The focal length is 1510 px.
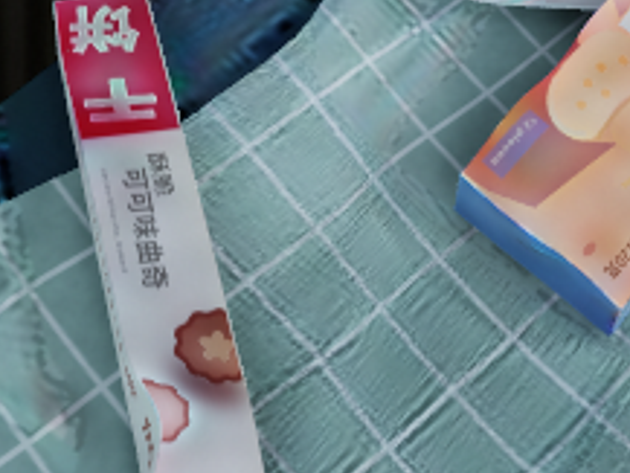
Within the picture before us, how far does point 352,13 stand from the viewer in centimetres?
71.3

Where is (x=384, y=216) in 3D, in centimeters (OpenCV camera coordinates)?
(3.1, -0.9, 66.9)

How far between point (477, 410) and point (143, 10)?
0.732 feet

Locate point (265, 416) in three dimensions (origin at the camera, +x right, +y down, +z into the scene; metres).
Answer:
(-0.020, 0.074, 0.624)

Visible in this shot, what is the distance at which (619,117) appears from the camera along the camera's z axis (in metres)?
0.65

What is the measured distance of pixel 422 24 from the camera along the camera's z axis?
0.72 meters

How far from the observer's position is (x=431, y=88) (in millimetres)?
706

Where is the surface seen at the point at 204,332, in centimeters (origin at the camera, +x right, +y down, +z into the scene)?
(-4.3, 3.7, 59.1)

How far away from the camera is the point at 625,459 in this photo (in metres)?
0.63

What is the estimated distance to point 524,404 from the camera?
644 millimetres

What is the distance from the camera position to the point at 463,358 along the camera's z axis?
2.133 ft

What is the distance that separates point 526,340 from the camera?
659 millimetres

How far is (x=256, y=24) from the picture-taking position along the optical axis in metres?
0.71
